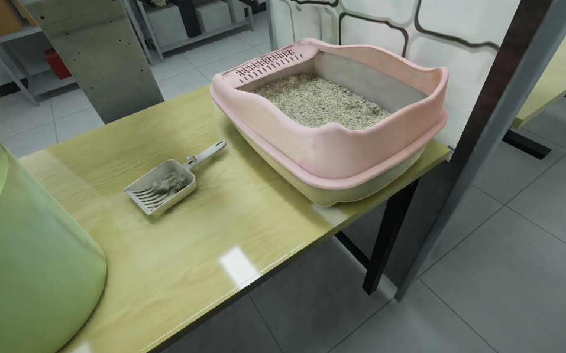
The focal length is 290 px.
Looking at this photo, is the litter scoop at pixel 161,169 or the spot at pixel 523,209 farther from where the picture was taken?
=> The spot at pixel 523,209
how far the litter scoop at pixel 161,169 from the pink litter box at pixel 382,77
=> 50.8 cm
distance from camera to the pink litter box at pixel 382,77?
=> 61.7 cm
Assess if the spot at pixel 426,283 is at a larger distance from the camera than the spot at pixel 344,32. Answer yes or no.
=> Yes
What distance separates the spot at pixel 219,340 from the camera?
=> 108.0 cm
